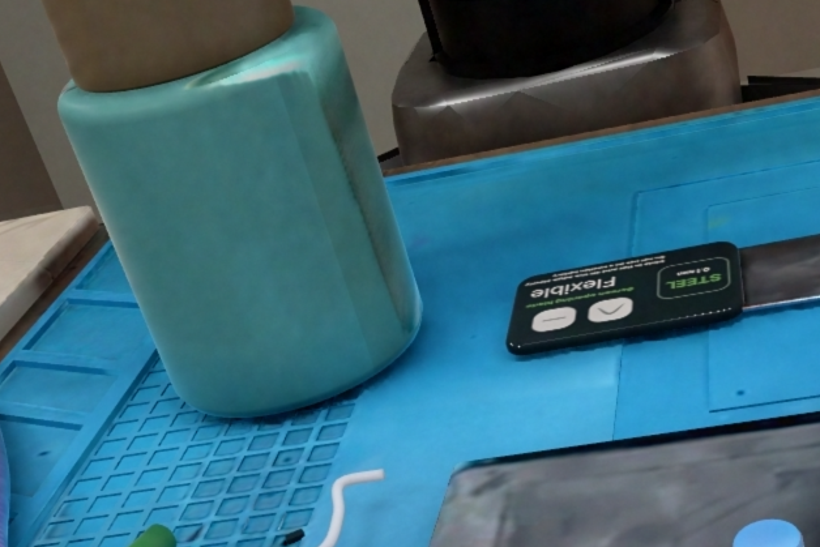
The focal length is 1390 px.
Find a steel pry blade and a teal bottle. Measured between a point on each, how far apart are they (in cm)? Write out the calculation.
Steel pry blade: pixel (699, 286), depth ≈ 31.0 cm
Teal bottle: pixel (278, 272), depth ≈ 29.3 cm
Gap in the image plane ≈ 9.1 cm
Depth gap = 31.0 − 29.3 = 1.7 cm
Straight-line distance = √(gap in the image plane² + depth gap²) = √(9.1² + 1.7²) = 9.3 cm
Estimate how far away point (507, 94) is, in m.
0.50
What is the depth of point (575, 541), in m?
0.22
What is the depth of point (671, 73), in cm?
49.7
